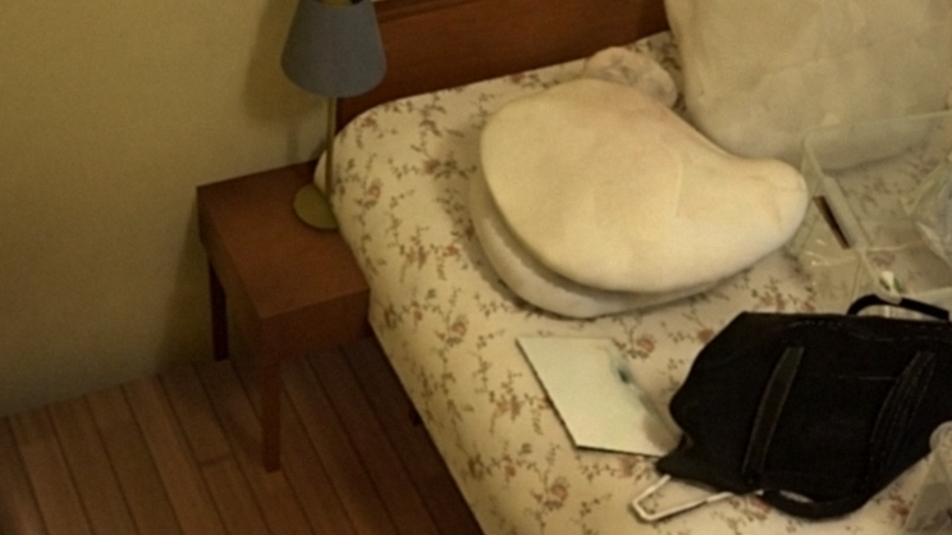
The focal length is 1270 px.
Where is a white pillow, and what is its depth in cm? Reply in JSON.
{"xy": [585, 213], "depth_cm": 206.0}
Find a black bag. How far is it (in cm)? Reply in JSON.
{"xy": [806, 426], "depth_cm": 192.2}
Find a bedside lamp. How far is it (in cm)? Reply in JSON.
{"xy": [328, 28], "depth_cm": 209.5}
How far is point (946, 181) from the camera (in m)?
2.184
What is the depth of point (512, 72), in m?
2.621
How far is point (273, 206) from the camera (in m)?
2.492
